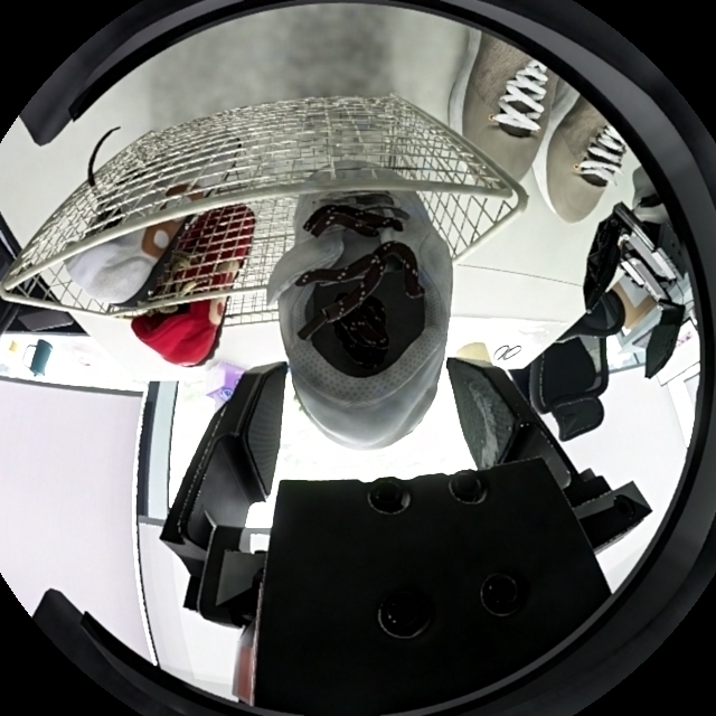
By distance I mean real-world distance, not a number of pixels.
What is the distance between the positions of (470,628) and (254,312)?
260 mm

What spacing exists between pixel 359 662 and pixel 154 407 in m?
1.21

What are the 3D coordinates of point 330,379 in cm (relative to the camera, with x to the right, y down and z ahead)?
(-0.6, 0.5, 6.4)

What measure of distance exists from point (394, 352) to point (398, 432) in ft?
0.15

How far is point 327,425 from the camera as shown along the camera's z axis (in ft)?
0.24

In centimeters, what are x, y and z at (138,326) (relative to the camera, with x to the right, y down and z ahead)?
(-15.6, -2.3, 16.2)

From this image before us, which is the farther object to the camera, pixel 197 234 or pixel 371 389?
pixel 197 234

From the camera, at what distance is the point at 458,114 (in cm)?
19.8

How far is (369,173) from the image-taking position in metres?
0.13

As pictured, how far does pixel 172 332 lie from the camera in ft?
0.56

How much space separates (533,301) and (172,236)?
624 mm

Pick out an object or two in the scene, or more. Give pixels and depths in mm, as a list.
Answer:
- wire basket [492, 166]: 89 mm
- small grey shoe [354, 323]: 98 mm

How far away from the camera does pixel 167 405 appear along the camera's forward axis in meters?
1.02

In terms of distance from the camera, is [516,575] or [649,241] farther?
[649,241]

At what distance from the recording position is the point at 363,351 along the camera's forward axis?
10.8 cm

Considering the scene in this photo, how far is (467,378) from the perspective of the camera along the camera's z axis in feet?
0.30

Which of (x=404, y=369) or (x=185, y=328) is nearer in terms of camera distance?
(x=404, y=369)

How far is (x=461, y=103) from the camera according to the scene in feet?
0.61
